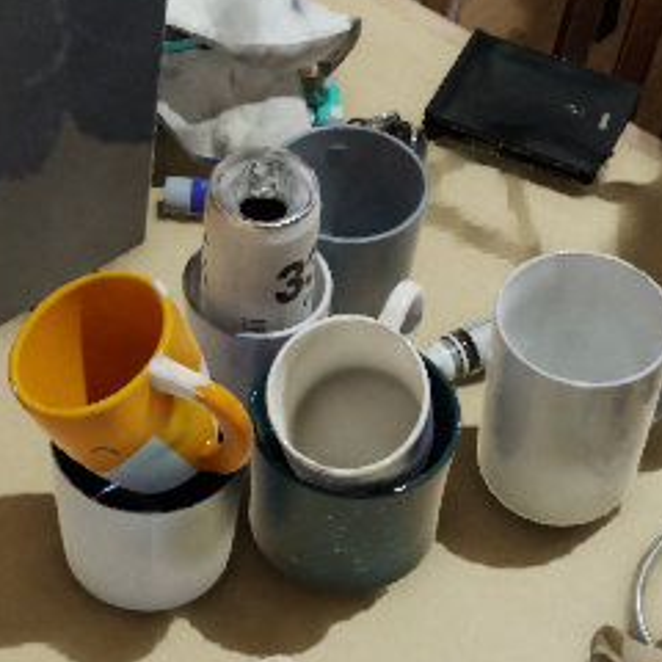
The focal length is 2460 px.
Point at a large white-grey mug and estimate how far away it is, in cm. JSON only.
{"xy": [580, 326], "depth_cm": 127.0}
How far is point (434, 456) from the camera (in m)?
1.25
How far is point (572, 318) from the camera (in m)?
1.27
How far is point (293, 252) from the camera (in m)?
1.21
